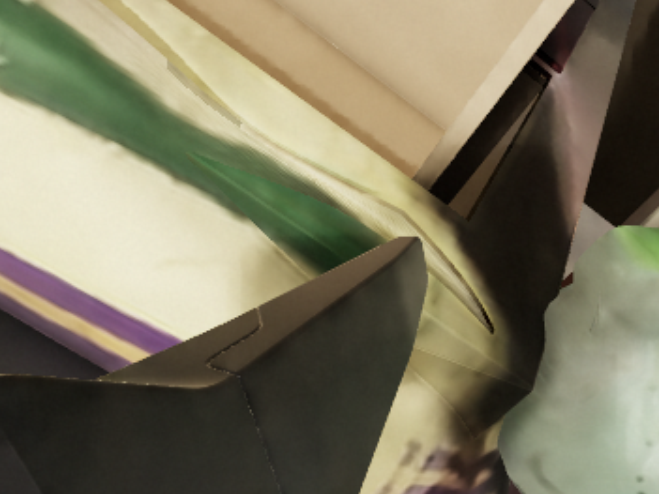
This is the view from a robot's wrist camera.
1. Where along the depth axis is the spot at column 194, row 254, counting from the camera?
22.7 centimeters.
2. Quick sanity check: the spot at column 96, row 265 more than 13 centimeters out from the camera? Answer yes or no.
Yes.
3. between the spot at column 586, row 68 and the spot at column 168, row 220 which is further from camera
The spot at column 586, row 68.
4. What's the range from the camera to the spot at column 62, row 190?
22.6 centimeters.
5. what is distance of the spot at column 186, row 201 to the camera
22.4 centimeters.
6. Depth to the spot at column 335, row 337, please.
8.6 centimeters.
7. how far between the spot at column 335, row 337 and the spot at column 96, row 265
16.2 centimeters.
